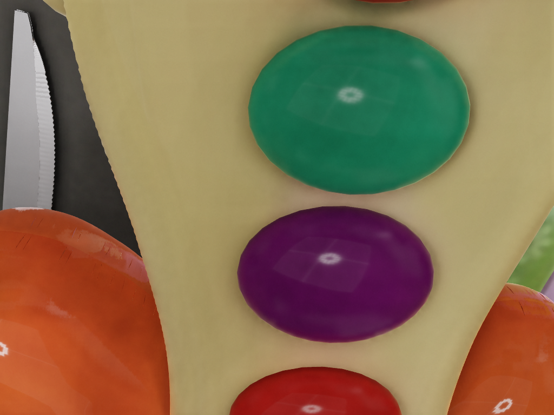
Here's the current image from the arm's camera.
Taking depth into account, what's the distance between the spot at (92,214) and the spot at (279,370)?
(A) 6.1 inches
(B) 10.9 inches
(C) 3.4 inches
A
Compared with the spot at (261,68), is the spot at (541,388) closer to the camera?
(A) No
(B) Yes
A
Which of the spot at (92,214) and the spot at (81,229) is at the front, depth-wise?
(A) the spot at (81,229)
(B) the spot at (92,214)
A
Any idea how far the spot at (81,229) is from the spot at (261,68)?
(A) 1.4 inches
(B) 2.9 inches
A
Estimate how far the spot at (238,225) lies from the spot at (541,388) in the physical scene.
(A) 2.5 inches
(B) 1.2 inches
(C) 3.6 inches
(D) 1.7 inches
D
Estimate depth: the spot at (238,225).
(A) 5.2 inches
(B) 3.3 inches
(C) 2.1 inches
C
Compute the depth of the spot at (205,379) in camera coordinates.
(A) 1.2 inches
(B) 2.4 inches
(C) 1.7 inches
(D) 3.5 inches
B
